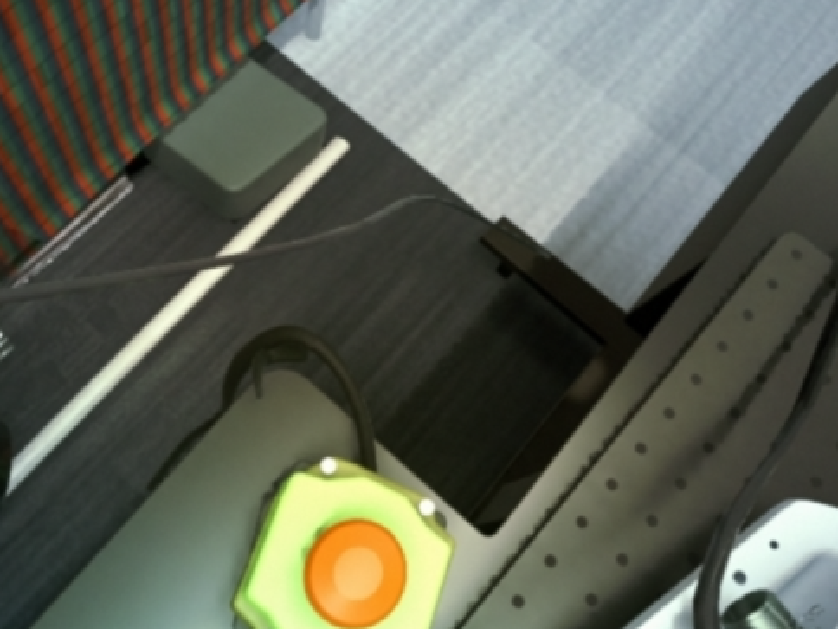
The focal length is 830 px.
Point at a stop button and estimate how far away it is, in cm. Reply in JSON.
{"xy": [357, 531], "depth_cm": 32.8}
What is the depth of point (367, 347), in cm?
132.5
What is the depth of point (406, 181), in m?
1.432
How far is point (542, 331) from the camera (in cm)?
135.4
